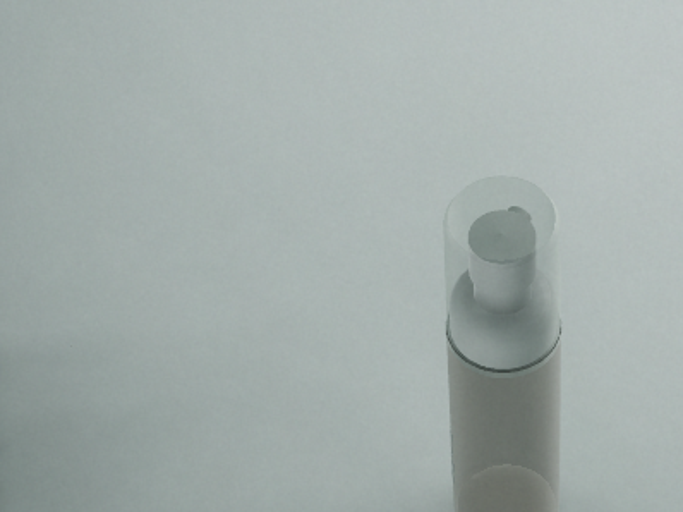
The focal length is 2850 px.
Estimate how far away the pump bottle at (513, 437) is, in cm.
75.1
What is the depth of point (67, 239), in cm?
84.5
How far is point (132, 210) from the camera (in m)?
0.852
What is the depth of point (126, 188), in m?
0.858
